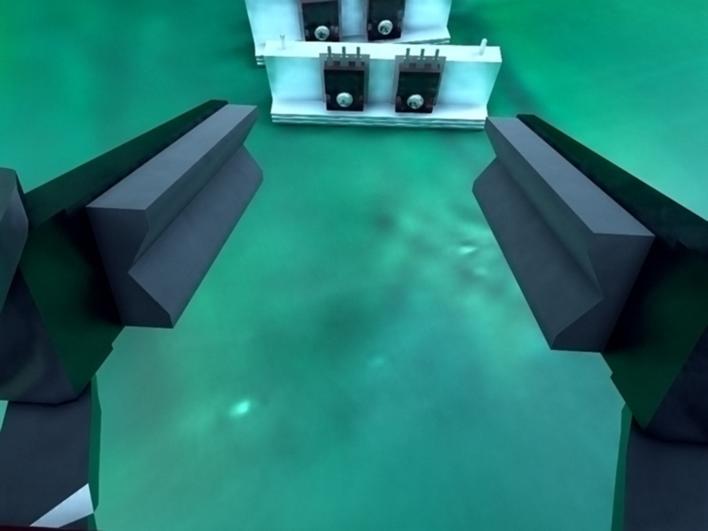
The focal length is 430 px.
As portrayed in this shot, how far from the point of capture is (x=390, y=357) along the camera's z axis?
5.78 inches

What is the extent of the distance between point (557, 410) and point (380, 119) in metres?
0.131

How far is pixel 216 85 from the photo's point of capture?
0.666ft

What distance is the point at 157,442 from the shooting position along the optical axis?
0.443ft

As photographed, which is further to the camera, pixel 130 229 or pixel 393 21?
pixel 393 21

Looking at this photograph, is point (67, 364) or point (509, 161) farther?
point (509, 161)

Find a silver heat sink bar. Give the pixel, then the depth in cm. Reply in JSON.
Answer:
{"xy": [333, 97], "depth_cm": 18.0}

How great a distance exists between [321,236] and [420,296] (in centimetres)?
4.4

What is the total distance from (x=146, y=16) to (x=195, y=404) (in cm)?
20.2

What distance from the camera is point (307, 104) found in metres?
0.189

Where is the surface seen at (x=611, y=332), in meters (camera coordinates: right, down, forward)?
(0.036, 0.009, 0.061)

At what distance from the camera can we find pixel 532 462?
13.3 centimetres

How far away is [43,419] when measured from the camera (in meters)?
0.052

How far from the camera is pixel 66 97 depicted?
20.0 cm

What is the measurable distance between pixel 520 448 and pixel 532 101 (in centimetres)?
14.9

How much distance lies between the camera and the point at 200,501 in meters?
0.128

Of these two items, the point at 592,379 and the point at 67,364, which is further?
the point at 592,379

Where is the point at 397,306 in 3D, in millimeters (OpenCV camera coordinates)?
(16, 15, 155)
